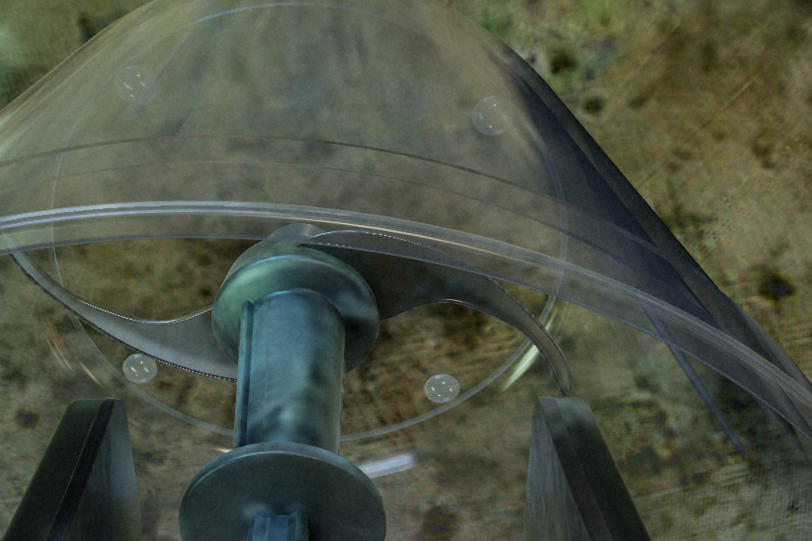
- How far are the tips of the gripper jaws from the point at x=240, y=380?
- 2.6 cm.
